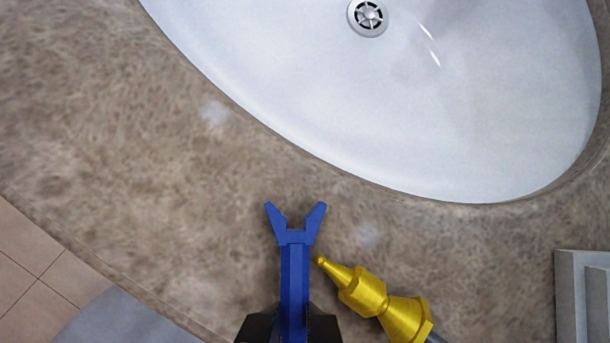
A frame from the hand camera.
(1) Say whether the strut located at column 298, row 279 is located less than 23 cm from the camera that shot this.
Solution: Yes
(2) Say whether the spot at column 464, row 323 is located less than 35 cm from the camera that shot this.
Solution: Yes
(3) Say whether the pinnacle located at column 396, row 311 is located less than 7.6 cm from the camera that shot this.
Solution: No
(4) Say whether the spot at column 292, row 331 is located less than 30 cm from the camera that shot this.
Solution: Yes
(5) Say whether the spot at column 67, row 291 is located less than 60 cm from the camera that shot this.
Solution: No
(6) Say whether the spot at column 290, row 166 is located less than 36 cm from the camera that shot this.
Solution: Yes
